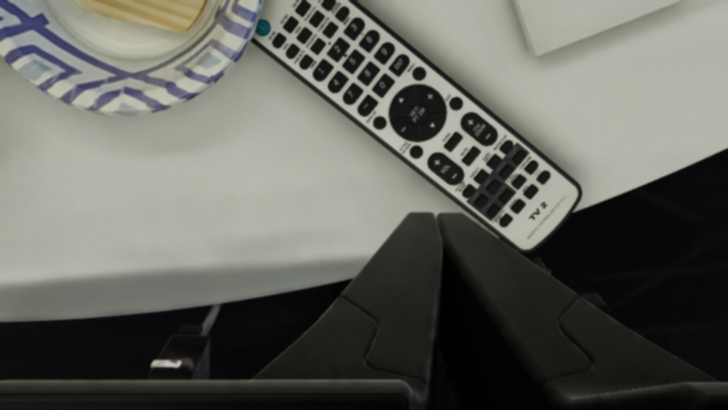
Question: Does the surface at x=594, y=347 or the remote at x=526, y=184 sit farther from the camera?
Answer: The remote at x=526, y=184.

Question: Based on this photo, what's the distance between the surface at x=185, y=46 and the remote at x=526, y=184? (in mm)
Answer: About 197 millimetres.

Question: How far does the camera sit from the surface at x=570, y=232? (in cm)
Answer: About 119.3 centimetres.

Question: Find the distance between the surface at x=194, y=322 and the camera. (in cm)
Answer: About 124.7 centimetres.

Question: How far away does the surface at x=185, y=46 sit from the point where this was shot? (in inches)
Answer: About 15.0 inches.

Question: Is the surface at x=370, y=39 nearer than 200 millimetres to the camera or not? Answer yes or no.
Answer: No.

